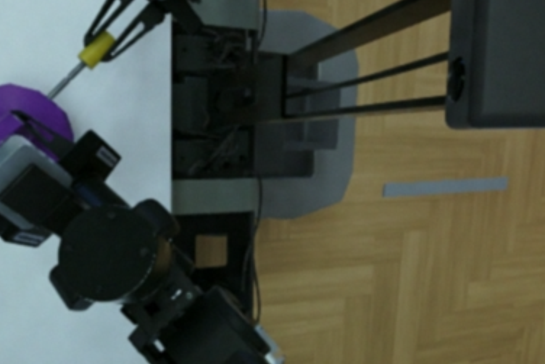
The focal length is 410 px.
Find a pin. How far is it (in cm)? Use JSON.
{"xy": [93, 57], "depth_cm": 37.6}
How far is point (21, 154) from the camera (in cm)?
24.3
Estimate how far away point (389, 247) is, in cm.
154.3
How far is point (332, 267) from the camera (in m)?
1.477
